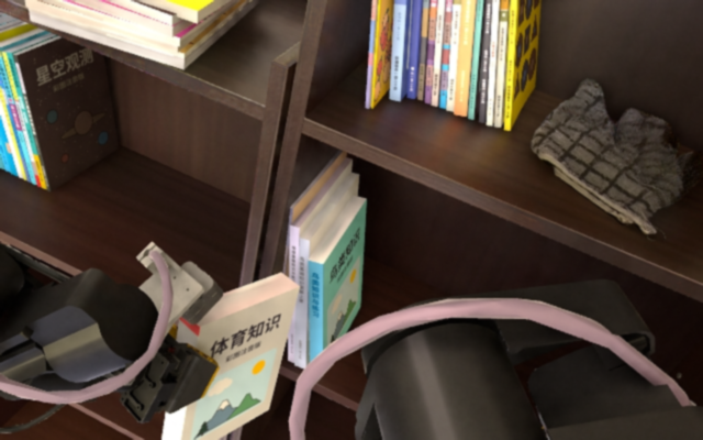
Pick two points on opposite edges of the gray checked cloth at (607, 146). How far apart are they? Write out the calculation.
Real size ≈ 16.3 cm
Endpoints: (555, 108), (679, 199)
Apparent size = √((679 - 555)² + (199 - 108)²) = 154 px
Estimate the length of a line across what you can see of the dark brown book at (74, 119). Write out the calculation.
Real size ≈ 23.1 cm
Endpoints: (53, 37), (87, 168)
Apparent size = √((87 - 53)² + (168 - 37)²) = 135 px
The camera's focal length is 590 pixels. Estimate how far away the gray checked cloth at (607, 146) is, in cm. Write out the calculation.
Depth = focal length · real size / apparent size = 590 · 16.3 / 154 = 62.4 cm
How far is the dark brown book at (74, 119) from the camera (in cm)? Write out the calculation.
Depth = focal length · real size / apparent size = 590 · 23.1 / 135 = 101.0 cm
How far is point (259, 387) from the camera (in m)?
0.701
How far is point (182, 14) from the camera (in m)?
0.570
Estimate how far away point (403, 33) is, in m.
0.613
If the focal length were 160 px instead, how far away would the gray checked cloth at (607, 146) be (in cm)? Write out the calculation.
Depth = focal length · real size / apparent size = 160 · 16.3 / 154 = 16.9 cm
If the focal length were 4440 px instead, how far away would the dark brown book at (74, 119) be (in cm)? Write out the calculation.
Depth = focal length · real size / apparent size = 4440 · 23.1 / 135 = 759.7 cm
